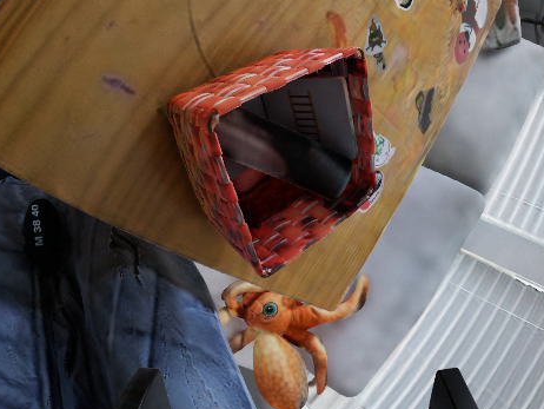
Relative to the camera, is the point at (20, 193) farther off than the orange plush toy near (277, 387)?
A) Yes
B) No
B
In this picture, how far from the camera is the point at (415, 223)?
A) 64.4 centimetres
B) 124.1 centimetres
B
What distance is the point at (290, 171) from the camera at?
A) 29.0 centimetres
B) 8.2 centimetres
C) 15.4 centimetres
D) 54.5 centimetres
A
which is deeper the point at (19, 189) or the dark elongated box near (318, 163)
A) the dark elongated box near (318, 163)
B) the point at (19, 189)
B
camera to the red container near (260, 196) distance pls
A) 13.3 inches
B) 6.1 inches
A
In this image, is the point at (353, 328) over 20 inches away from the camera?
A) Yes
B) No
A
